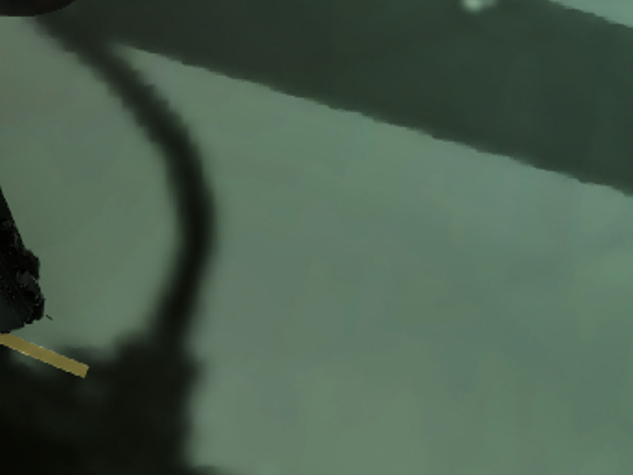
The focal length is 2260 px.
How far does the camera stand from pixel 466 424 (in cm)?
35.5

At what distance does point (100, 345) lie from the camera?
35.5 cm

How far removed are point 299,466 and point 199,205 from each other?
2.00 inches

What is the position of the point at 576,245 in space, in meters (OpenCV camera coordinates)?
(0.043, 0.001, 0.378)

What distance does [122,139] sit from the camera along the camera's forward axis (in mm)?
379

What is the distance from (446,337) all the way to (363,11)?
0.227ft

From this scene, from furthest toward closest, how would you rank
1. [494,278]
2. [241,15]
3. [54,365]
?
[241,15]
[494,278]
[54,365]

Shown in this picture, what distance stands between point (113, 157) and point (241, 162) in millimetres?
22

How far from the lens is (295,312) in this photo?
14.29 inches

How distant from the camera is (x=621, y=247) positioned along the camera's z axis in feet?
1.24

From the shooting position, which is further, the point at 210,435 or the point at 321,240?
the point at 321,240

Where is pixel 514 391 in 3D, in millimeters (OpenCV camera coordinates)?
(31, 24, 359)

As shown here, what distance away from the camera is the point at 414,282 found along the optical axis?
0.37 m

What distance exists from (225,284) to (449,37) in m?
0.07

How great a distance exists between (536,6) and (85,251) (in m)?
0.10

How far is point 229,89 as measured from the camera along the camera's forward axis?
388 mm

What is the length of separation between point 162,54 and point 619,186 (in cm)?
8.2

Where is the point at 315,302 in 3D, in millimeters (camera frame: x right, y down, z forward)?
(0, 11, 364)

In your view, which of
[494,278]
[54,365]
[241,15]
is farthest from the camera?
[241,15]

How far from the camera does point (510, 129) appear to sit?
0.39 metres

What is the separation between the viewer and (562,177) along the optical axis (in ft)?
1.26

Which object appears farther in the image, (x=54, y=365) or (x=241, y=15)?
(x=241, y=15)

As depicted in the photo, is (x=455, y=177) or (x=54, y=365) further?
(x=455, y=177)
